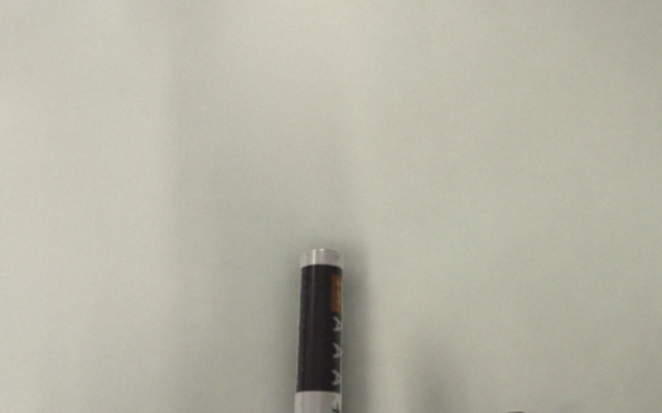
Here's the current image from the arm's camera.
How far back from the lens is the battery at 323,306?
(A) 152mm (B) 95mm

A

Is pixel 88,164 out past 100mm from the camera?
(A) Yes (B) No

A

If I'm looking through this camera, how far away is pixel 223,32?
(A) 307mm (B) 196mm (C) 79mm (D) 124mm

B

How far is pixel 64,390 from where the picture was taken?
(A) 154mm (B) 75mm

A

